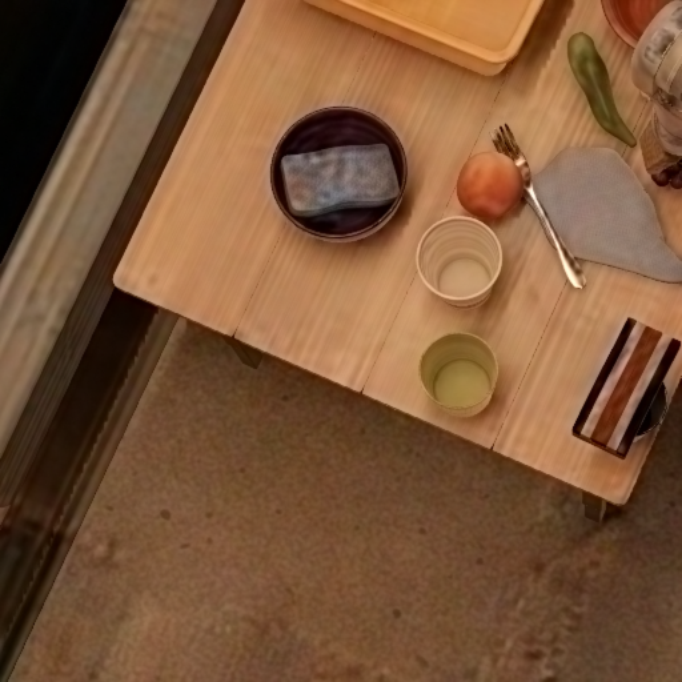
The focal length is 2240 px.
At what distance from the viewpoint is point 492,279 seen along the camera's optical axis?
2252 mm

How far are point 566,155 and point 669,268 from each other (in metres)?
0.165

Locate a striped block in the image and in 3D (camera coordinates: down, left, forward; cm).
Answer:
[633, 356], at (1.5, -28.6, 219.4)

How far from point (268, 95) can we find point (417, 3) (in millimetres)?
191

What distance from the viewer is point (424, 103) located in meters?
2.420

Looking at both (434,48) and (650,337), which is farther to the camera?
(434,48)

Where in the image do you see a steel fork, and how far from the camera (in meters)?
[576,280], 2.352 meters

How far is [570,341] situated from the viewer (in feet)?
7.695

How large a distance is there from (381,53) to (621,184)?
0.300 metres

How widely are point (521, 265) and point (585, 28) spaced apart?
0.895 feet

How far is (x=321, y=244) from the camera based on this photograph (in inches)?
94.34

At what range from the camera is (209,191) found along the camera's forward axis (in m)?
2.422

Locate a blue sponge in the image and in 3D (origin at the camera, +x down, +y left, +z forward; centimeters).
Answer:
(342, 176), at (-17.1, -0.2, 233.3)

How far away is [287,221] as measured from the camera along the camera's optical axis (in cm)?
240.6

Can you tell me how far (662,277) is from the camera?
2345 millimetres

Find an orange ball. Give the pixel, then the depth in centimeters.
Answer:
(486, 184), 232.1 centimeters

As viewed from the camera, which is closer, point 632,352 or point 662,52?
point 662,52

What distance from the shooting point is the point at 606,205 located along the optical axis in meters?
2.368

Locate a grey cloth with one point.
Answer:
(617, 211)

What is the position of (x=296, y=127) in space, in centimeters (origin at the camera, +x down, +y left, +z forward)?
(-22.4, 4.7, 234.6)

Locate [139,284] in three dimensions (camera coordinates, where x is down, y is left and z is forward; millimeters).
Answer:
(-61, 217, 2407)

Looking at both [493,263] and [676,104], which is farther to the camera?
[493,263]
